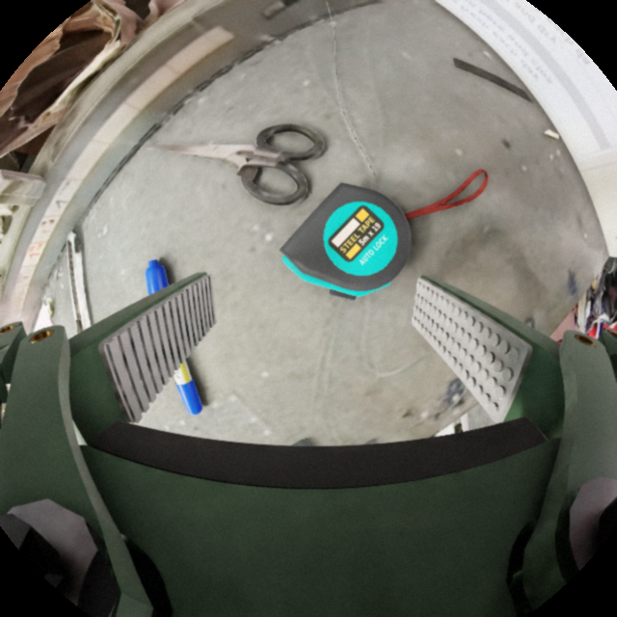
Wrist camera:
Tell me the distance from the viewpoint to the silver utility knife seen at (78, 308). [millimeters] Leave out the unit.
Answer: 213
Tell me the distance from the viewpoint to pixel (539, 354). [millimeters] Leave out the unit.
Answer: 39
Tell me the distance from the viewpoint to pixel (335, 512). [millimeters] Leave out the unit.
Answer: 16
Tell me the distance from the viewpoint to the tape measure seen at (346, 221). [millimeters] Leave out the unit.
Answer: 160
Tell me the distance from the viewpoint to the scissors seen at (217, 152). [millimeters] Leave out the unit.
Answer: 185
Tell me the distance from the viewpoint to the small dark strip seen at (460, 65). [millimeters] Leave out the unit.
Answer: 148
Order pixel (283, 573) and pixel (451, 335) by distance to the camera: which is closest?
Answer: pixel (283, 573)
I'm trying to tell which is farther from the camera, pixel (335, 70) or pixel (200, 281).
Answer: pixel (335, 70)
